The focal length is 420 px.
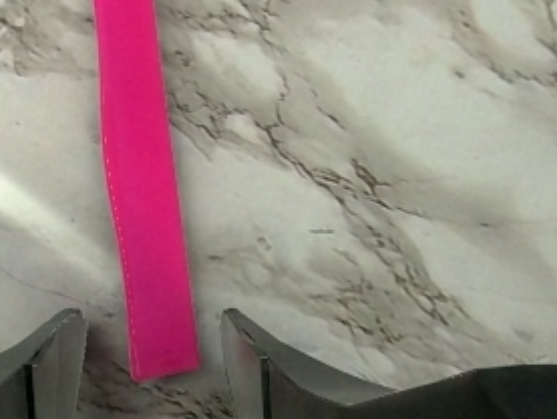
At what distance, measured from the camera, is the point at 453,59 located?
0.695 ft

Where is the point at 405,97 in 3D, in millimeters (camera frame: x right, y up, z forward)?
(45, 44, 201)

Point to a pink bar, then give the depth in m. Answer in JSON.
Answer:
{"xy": [121, 91], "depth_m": 0.152}

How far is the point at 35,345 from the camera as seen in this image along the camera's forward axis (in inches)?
3.54

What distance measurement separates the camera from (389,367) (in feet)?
0.556

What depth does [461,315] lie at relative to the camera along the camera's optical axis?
182 millimetres

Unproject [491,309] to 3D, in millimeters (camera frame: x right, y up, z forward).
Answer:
(74, -40, 186)

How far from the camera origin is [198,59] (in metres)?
0.183

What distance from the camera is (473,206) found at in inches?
7.71

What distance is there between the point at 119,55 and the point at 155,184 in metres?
0.051

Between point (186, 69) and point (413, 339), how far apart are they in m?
0.139

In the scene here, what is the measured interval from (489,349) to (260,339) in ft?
0.358

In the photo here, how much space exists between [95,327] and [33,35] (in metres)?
0.128

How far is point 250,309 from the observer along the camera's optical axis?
161mm

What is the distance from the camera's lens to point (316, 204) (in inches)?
7.06
